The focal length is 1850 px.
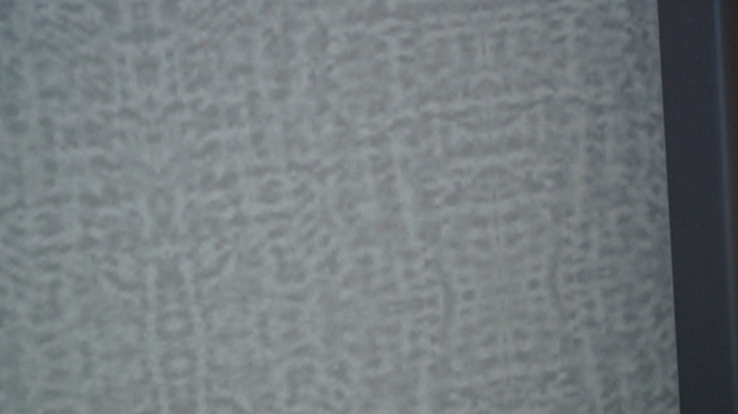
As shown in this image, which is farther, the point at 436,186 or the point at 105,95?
the point at 436,186

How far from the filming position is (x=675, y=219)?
1.056 feet

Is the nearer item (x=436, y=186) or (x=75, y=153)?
(x=75, y=153)

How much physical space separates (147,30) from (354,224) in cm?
4.7

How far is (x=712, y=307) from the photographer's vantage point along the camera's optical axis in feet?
1.030

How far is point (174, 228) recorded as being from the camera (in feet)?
0.972

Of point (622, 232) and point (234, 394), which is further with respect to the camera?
point (622, 232)

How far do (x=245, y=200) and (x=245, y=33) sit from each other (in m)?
0.027

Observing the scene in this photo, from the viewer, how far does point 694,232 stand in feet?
1.037

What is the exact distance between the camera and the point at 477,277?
0.316m

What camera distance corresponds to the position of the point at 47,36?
285 millimetres

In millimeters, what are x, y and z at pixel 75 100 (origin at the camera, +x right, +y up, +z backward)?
(-46, 17, -288)

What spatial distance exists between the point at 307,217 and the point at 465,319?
0.034m

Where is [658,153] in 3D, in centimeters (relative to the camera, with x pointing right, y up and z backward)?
(5.1, 0.9, -32.4)

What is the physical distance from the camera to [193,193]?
296 mm

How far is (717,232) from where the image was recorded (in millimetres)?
309

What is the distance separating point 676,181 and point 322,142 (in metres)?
0.063

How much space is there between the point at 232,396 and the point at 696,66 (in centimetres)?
9.4

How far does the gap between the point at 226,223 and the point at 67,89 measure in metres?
0.034

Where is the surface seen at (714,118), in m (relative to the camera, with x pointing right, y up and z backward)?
(0.057, 0.015, -0.304)

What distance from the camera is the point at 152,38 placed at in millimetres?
290
